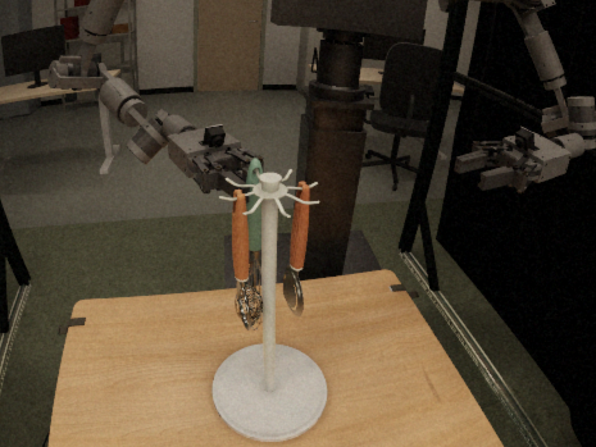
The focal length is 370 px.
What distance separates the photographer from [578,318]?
3.744 ft

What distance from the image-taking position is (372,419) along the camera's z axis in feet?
1.929

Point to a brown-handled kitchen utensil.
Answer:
(299, 232)

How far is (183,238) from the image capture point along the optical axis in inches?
81.75

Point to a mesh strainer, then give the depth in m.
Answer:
[240,274], 0.442 m

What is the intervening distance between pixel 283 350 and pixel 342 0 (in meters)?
0.711

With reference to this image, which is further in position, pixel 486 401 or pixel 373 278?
pixel 486 401

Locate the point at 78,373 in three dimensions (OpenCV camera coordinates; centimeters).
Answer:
(-43.1, 29.6, 59.9)

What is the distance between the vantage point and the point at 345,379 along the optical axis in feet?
2.166

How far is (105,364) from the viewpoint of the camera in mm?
630

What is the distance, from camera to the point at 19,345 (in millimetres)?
1296

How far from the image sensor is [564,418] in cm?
115.5

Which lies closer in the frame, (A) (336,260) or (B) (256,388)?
(B) (256,388)

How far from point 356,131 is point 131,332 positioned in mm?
677

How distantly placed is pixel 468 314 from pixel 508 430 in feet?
2.193

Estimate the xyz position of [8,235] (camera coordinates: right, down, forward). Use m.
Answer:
(-1.397, 0.064, 1.404)

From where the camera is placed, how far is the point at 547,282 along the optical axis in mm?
1313

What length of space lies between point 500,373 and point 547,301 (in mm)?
383

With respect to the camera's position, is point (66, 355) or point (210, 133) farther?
point (66, 355)
